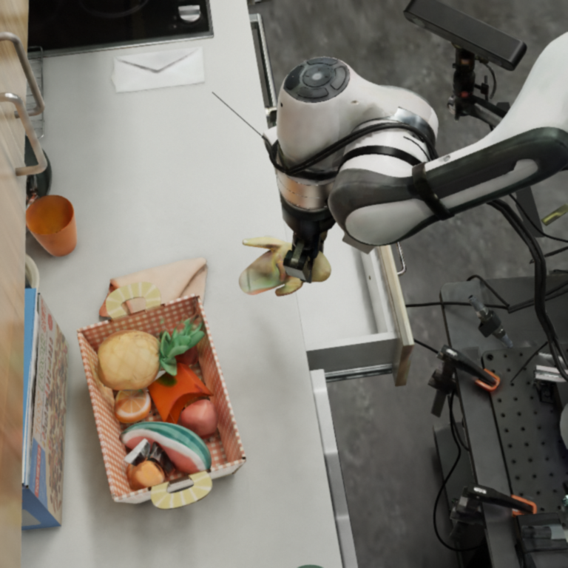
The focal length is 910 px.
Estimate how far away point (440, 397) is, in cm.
158.9
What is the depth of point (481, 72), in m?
2.848
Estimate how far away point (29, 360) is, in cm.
117.5
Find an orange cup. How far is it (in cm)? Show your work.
Location: (42, 217)
Opposite edges: (51, 195), (51, 254)
Apparent size = 254 - 195 = 59 px
Physical size ≈ 9.5 cm
Depth = focal length * physical size / apparent size = 910 * 9.5 / 59 = 146.5 cm
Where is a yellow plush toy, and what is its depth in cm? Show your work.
Location: (271, 270)
Opposite edges: (272, 289), (274, 236)
Apparent size = sqrt((274 - 272)^2 + (289 - 236)^2) = 53 px
Physical size ≈ 7.4 cm
Depth = focal length * physical size / apparent size = 910 * 7.4 / 53 = 127.1 cm
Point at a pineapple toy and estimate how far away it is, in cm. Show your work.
Location: (116, 353)
Opposite edges: (97, 367), (197, 343)
Apparent size = sqrt((197 - 97)^2 + (367 - 343)^2) = 103 px
Physical size ≈ 14.1 cm
Depth = focal length * physical size / apparent size = 910 * 14.1 / 103 = 124.6 cm
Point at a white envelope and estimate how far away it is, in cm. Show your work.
Location: (171, 68)
Opposite edges: (111, 75), (203, 64)
Apparent size = sqrt((203 - 111)^2 + (75 - 64)^2) = 93 px
Physical size ≈ 17.0 cm
Depth = focal length * physical size / apparent size = 910 * 17.0 / 93 = 166.3 cm
